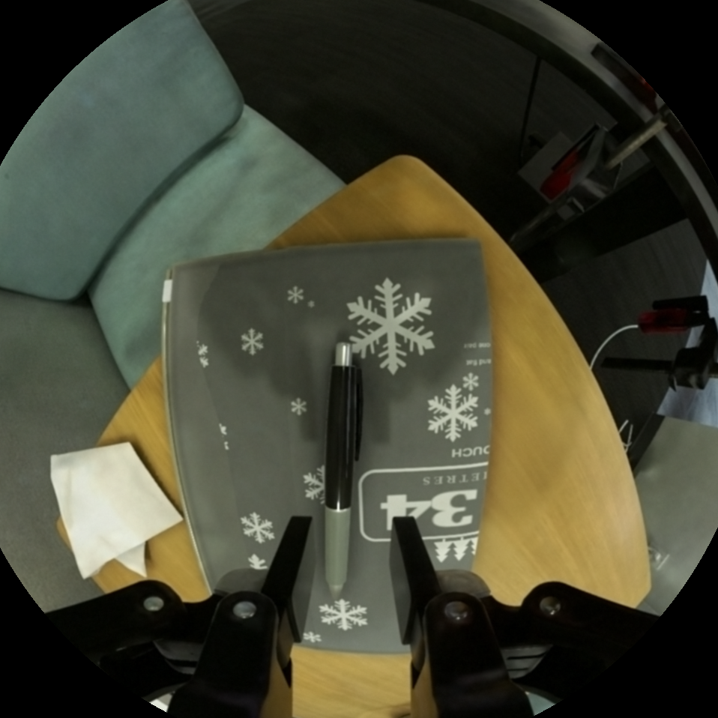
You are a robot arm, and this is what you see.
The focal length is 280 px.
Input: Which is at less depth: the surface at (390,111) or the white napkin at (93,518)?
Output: the white napkin at (93,518)
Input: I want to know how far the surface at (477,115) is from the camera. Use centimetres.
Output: 85.8 cm
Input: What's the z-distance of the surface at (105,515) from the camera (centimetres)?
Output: 11.3 cm
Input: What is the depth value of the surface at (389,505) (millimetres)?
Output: 124 mm
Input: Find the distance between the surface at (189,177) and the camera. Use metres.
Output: 0.438 m
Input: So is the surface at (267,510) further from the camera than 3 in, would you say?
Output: yes
